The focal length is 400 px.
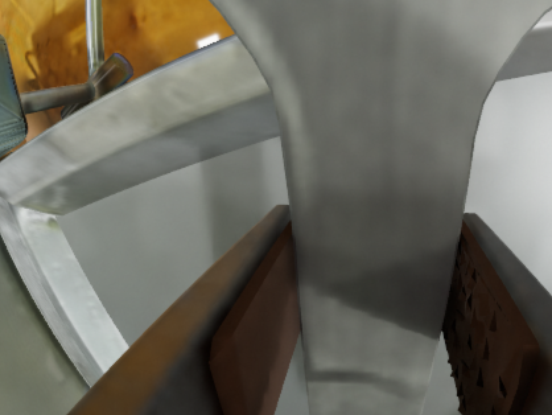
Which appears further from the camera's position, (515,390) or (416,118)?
(416,118)

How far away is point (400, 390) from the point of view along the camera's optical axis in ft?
0.28

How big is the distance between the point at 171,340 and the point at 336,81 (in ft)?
0.14

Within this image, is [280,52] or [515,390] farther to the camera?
[280,52]

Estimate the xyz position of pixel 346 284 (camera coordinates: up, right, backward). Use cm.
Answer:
(-1.5, 1.3, -7.3)

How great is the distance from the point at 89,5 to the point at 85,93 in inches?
3.21

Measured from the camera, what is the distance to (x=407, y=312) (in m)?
0.07

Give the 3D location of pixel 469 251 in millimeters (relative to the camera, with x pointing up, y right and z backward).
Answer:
(-7, 32, -60)

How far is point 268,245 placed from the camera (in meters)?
0.07

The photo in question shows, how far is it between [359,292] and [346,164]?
0.03 metres

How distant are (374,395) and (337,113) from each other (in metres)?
0.07

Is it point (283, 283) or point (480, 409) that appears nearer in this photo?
point (480, 409)

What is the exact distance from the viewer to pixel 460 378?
5.8 cm

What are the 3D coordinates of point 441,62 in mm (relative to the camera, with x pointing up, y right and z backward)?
(22, 24, -52)

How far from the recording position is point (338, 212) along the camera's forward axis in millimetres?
67

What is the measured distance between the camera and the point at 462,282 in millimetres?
64

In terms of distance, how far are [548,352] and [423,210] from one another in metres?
0.04

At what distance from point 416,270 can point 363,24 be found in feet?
0.14

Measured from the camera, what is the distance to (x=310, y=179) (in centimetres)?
6.5

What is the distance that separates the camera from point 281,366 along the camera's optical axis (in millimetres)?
66

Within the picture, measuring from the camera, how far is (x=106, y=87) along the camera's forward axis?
318 millimetres
